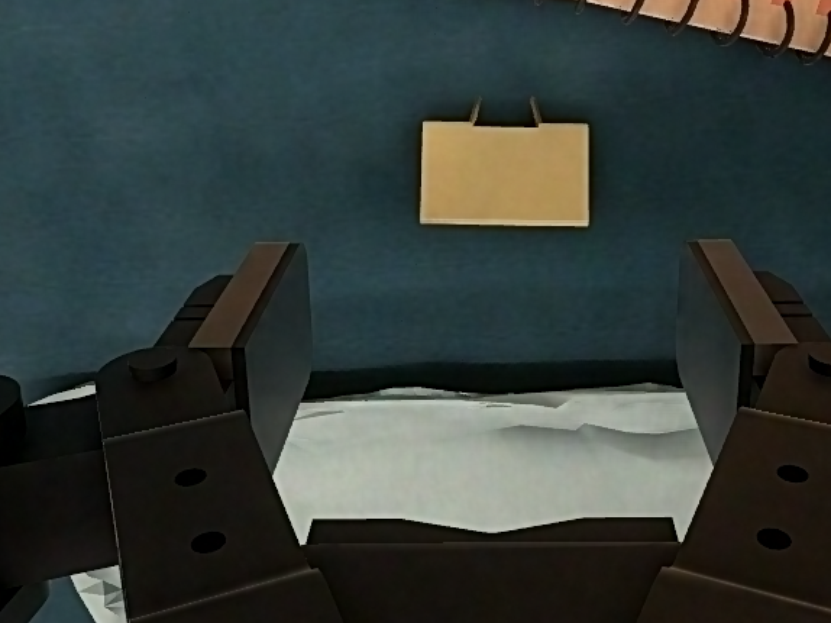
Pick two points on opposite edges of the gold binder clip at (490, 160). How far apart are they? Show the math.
Real size ≈ 3.2 cm
Edge pixels: (421, 159), (587, 162)
Apparent size = √((587 − 421)² + (162 − 159)²) = 166 px
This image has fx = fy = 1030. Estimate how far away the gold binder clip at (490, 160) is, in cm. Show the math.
Distance = focal length × real size / apparent size = 1030 × 3.2 / 166 = 19.9 cm
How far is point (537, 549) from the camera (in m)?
0.08
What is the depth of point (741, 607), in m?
0.07
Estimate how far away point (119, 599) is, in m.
0.23
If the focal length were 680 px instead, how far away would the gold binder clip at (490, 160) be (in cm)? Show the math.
Distance = focal length × real size / apparent size = 680 × 3.2 / 166 = 13.1 cm
